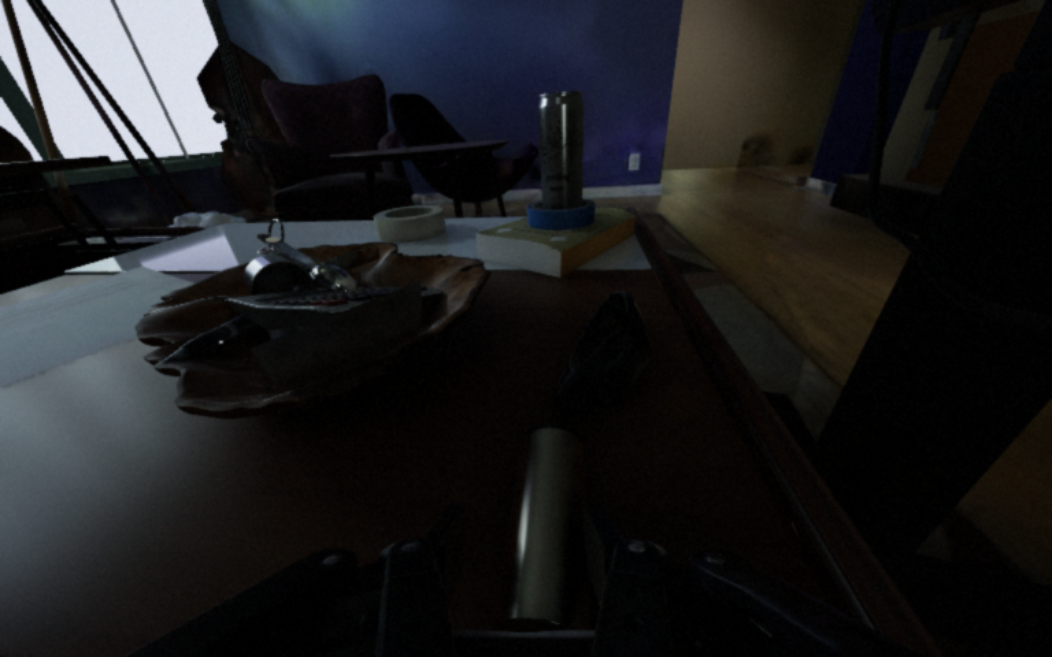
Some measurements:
**Question:** Compared to 3 inches, is the sunglasses at (584,381) wider? (Y/N)
**Answer:** N

**Question:** Camera-wise, the metal cylinder at (540,530) or the sunglasses at (584,381), which is closer? Reply in plain English.
**Answer:** The metal cylinder, by the look of it.

**Question:** How far away does the olive-green book at (493,241) sit from the point where this was shot? Reply in plain English.
**Answer:** Roughly 18.4 inches.

